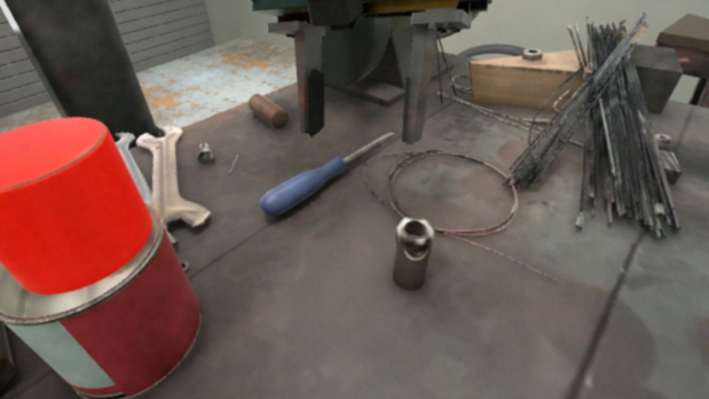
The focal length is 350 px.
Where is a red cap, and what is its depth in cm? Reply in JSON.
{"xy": [86, 219], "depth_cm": 13.3}
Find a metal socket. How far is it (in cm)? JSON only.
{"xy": [416, 244], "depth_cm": 19.4}
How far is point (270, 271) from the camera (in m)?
0.238
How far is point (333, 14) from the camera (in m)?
0.189
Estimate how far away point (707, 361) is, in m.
0.177
